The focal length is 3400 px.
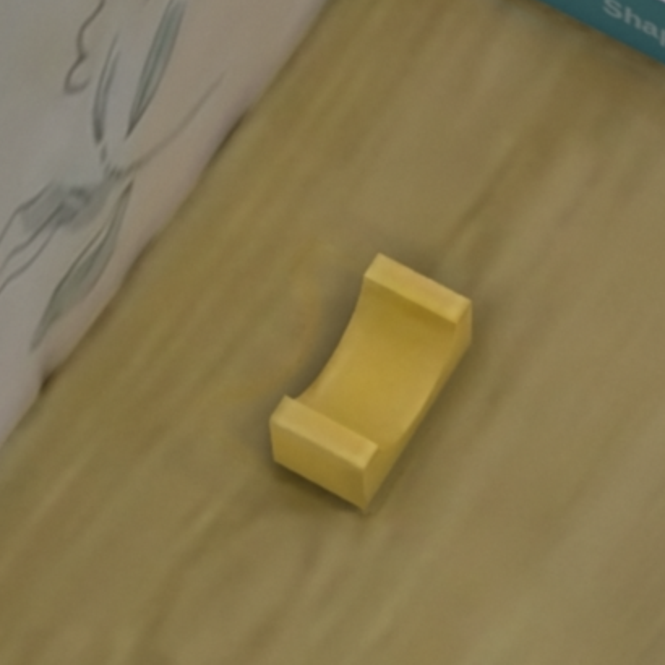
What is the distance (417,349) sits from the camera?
37.74 inches

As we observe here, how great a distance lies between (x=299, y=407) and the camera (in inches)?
36.90

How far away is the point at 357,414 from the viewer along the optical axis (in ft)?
3.129

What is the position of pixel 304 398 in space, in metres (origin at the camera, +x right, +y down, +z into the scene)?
(-0.008, 0.018, 0.953)

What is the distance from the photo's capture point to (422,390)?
958 millimetres

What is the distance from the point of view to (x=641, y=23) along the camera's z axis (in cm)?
100.0

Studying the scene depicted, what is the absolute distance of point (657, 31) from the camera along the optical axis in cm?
99.8

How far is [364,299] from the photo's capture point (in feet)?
3.151

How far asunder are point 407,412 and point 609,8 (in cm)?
14.1

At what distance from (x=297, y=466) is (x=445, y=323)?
58 millimetres

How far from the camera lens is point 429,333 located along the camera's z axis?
955 mm

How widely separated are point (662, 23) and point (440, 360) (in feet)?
0.405

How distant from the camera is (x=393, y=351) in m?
0.961

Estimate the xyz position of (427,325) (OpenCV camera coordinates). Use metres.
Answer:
(0.027, -0.002, 0.954)

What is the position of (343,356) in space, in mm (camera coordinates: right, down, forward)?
(3, 7, 964)

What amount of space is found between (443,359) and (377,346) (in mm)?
20
